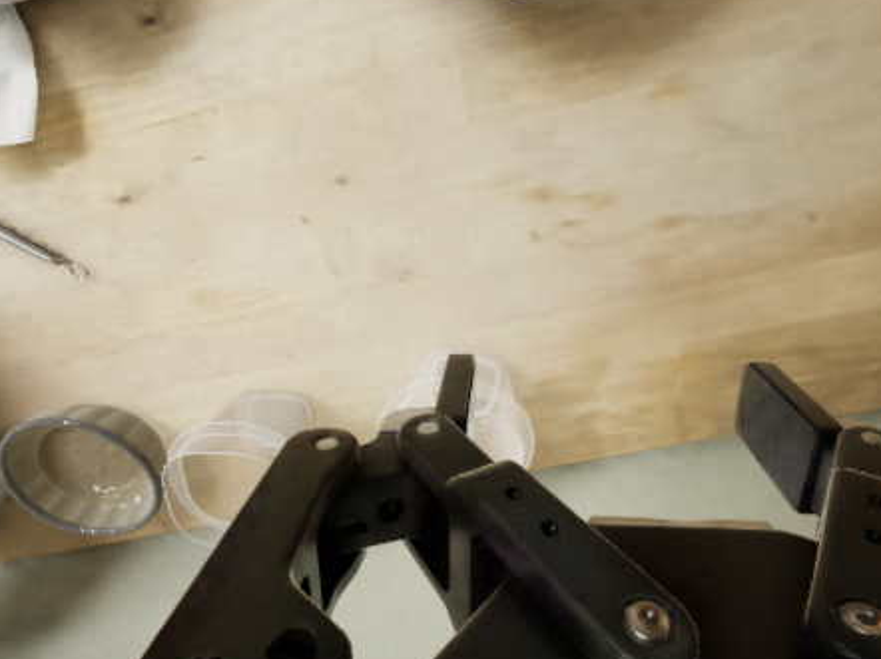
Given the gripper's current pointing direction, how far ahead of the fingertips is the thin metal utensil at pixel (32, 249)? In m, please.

0.119 metres from the fingertips.

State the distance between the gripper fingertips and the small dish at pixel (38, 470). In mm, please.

353 millimetres in a straight line.

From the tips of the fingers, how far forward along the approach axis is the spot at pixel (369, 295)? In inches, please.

Approx. 5.0 inches.

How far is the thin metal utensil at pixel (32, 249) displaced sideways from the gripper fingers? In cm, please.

26.0 centimetres to the left to line up with the thin metal utensil at pixel (32, 249).

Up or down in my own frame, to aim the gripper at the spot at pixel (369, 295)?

In the gripper's own frame, the vertical direction toward the spot at pixel (369, 295) is down.

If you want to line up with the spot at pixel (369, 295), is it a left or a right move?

Left, no doubt.

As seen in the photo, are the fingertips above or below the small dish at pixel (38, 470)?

The fingertips appear above the small dish at pixel (38, 470) in the photo.

